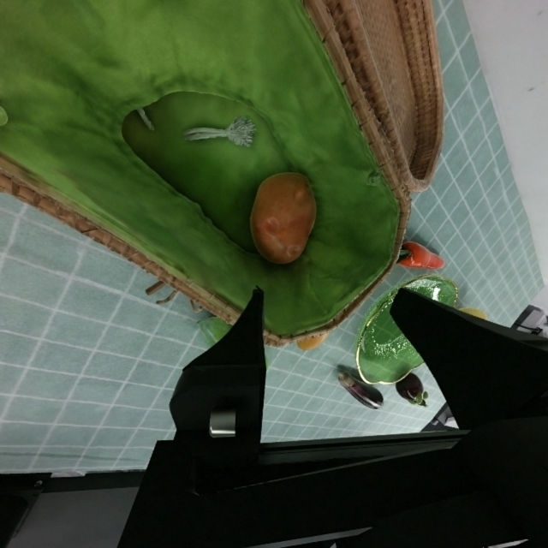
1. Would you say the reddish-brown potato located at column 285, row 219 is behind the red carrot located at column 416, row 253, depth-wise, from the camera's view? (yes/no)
no
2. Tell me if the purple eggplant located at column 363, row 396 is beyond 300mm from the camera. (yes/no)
yes
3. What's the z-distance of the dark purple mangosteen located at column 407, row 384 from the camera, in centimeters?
45.5cm
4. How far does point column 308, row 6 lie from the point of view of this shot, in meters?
0.088m
